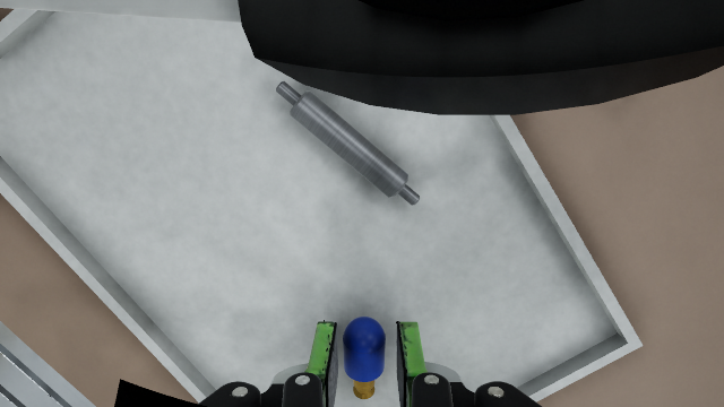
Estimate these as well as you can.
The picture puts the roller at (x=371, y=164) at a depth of 161 millimeters.
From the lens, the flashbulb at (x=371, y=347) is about 173 millimeters away.
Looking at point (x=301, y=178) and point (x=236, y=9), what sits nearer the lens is point (x=236, y=9).
